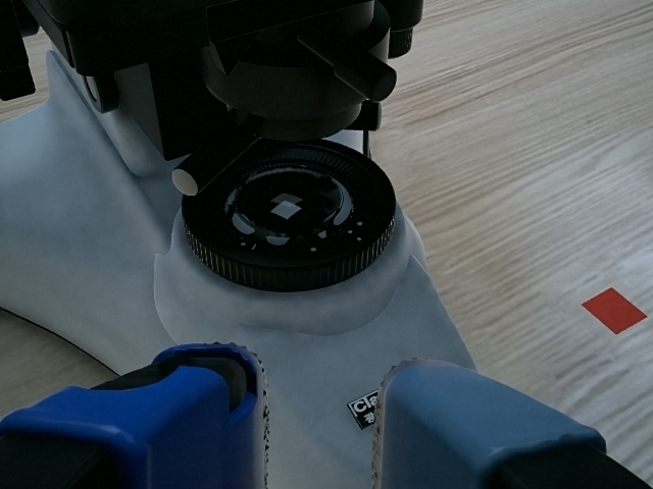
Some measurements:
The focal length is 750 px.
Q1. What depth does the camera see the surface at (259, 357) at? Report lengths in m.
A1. ~0.207m

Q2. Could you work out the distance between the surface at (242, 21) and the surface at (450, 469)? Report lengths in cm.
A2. ~8.4cm

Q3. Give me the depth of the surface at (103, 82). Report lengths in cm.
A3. ~23.7cm

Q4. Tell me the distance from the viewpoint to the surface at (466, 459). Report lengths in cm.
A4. ~5.0cm

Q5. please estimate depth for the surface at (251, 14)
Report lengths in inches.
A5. ~4.6in

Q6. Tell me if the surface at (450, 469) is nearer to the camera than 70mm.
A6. yes

